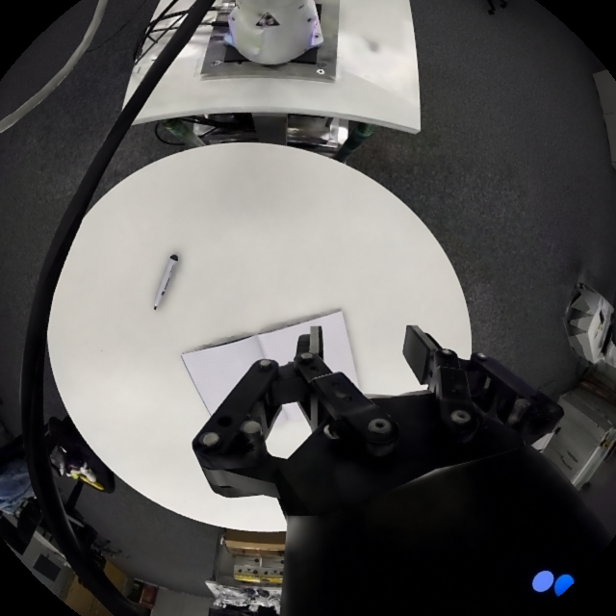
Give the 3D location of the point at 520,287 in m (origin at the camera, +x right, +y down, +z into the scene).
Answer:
(1.403, -0.137, 1.347)

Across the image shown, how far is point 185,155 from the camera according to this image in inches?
16.08

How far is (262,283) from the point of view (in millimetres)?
490

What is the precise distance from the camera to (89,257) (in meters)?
0.437

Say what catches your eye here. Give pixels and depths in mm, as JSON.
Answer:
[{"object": "white marker", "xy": [174, 261], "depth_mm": 448}]

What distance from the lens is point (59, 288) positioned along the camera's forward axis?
1.458 ft

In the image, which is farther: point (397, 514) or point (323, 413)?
point (323, 413)

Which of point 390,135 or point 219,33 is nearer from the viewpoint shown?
point 219,33

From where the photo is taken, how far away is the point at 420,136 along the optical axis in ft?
3.508

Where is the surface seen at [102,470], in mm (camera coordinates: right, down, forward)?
(-1050, 829, 874)

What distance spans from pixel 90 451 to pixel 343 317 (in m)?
1.353

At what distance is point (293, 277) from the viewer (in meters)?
0.492

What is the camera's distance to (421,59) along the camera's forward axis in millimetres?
924

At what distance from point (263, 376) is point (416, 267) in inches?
18.97

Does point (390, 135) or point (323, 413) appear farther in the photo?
point (390, 135)

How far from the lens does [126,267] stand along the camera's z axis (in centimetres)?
45.5

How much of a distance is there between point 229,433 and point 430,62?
1.845 m

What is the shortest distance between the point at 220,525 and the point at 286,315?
867mm
